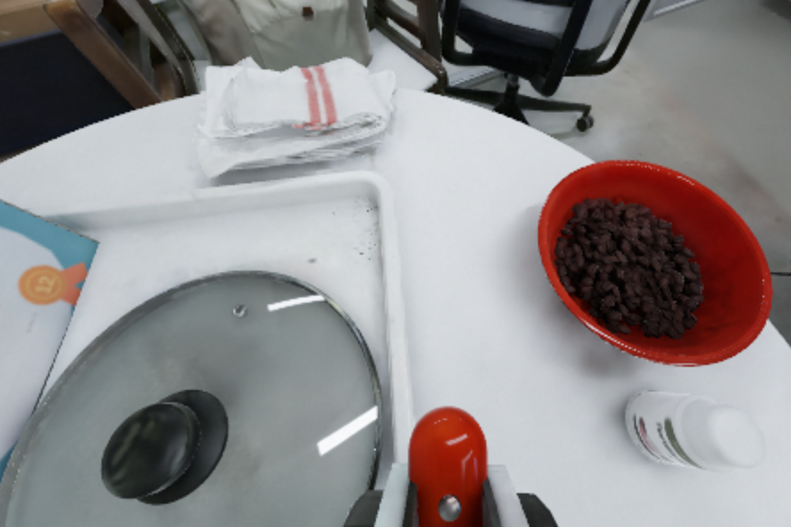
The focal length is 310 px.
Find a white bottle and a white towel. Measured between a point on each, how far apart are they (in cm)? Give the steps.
White bottle: pixel (709, 431), depth: about 16.8 cm
White towel: pixel (353, 95), depth: about 31.7 cm
Gap in the image plane: about 34.3 cm
Depth gap = 31.7 - 16.8 = 14.9 cm
Straight-line distance = sqrt(gap in the image plane^2 + depth gap^2) = sqrt(34.3^2 + 14.9^2) = 37.4 cm
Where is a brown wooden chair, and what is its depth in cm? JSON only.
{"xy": [79, 13], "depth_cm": 38.4}
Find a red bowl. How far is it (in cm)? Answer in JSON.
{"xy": [736, 291], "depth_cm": 23.0}
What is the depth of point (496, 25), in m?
0.865
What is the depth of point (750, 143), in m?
1.347
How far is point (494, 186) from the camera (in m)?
0.323
